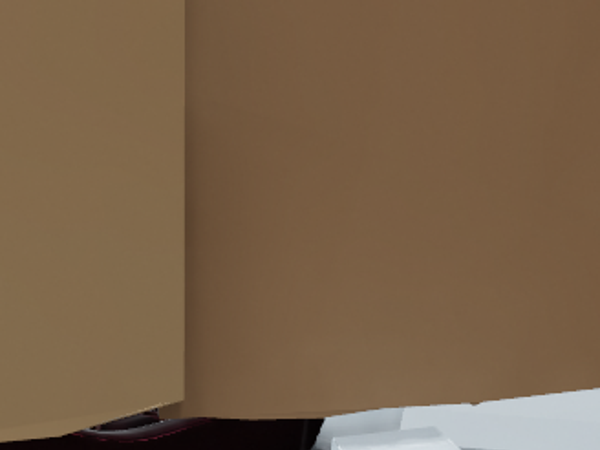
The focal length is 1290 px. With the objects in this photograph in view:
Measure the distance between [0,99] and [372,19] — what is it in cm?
15.4

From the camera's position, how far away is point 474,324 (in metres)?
0.582

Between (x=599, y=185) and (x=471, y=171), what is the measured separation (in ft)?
0.211

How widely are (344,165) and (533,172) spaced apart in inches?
3.48

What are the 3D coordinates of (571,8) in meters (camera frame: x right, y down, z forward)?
(0.117, -0.093, 0.561)

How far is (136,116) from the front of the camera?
514mm

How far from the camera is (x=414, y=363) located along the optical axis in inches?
22.76

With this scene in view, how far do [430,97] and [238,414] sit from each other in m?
0.160

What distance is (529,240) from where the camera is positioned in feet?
1.903

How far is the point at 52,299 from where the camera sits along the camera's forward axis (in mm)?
520

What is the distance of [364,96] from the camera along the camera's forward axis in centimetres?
54.2

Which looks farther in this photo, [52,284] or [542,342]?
[542,342]

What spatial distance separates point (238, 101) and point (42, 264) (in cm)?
10.3

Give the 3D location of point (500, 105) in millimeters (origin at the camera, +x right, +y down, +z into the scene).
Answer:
(87, -52, 561)

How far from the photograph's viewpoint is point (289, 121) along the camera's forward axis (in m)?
0.535

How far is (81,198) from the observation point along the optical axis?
0.515 meters

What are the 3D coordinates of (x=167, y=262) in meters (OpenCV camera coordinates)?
(-0.055, 0.015, 0.530)

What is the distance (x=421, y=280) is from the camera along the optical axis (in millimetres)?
570

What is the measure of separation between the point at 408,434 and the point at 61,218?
0.199 meters
